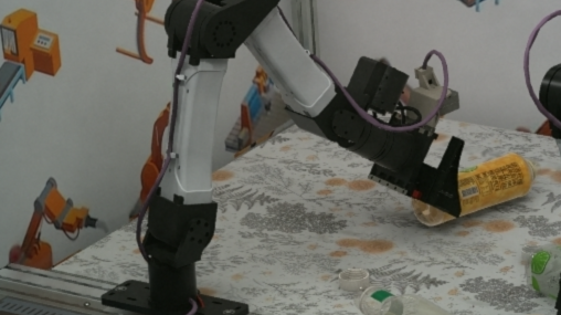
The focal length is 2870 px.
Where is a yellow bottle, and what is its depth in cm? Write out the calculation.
Location: (498, 178)
Edge pixels: (490, 160), (503, 202)
Span in the image = sqrt((503 - 490)^2 + (202 - 160)^2) = 44 px
Actual span: about 6.2 cm
Depth = focal length * actual span / span in the image = 2870 * 6.2 / 44 = 404.4 cm
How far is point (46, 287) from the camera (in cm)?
392.5
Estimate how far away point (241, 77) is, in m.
4.417
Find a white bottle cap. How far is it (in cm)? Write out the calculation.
Location: (361, 277)
Edge pixels: (339, 280), (368, 280)
Span in the image = 368 - 339 = 29 px
Actual span: about 3.9 cm
Depth = focal length * actual span / span in the image = 2870 * 3.9 / 29 = 386.0 cm
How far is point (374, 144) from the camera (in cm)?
390.2
